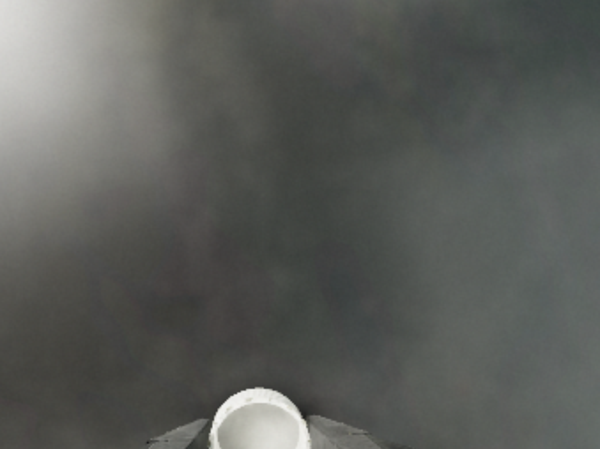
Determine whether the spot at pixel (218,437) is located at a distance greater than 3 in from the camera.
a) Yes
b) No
a
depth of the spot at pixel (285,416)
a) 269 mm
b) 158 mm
b
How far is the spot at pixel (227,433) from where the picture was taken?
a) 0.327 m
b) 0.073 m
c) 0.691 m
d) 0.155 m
d
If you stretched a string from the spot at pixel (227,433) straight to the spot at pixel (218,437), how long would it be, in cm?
0.3 cm
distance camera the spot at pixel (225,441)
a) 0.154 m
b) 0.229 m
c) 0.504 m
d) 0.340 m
a
